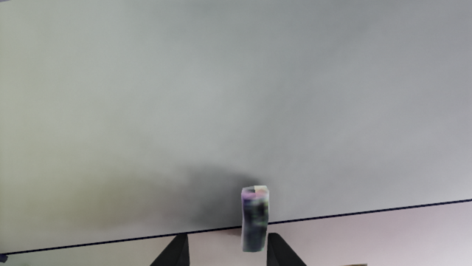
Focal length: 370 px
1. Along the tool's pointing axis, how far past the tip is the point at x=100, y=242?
The point at x=100, y=242: 0.7 cm.
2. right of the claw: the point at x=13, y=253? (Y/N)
N
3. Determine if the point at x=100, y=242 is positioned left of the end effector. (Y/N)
Y
